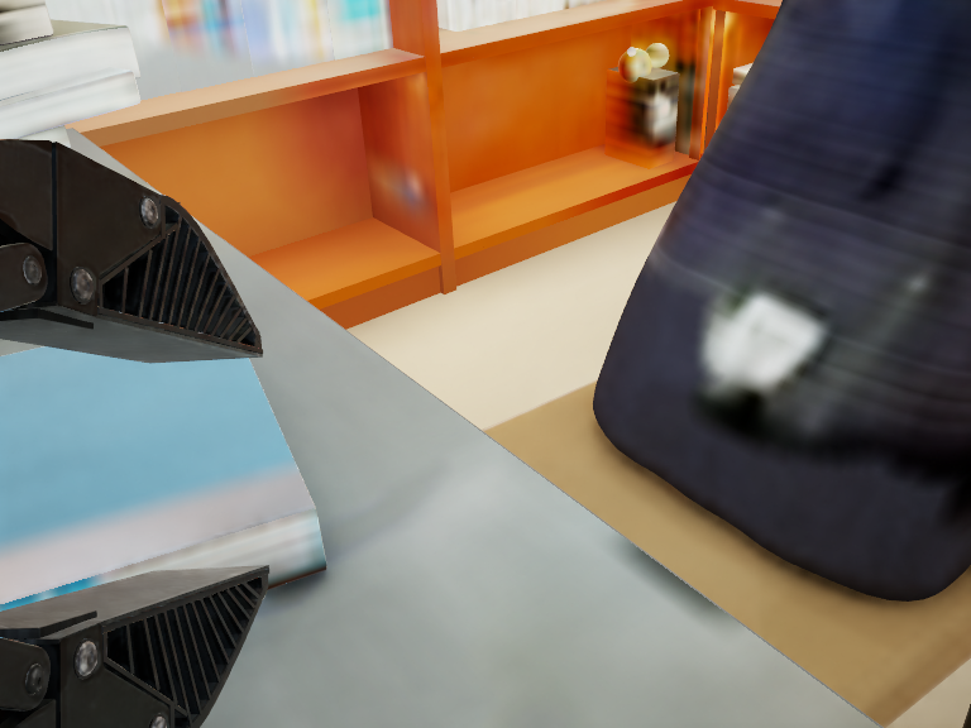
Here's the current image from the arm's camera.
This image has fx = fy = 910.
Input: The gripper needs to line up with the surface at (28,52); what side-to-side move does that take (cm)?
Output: 21.9 to the left
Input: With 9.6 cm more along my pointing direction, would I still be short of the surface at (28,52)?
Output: Yes
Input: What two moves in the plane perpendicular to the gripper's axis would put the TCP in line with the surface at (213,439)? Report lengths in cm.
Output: 5.1 to the left, 1.1 up
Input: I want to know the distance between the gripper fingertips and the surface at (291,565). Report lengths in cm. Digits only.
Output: 9.1
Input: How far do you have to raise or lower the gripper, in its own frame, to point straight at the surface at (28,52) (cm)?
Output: 21.2 up
